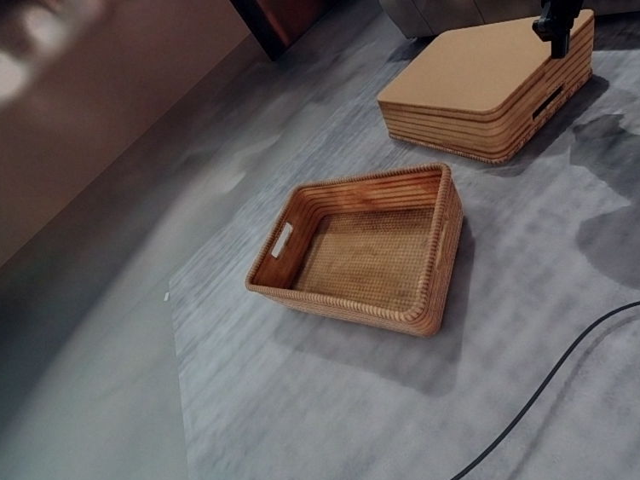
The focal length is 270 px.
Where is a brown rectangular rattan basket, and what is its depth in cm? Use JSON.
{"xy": [366, 221], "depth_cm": 67.7}
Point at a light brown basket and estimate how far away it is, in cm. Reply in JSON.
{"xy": [507, 82], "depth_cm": 51.6}
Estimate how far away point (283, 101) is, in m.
1.68
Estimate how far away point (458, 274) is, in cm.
48.8
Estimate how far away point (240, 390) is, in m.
0.60
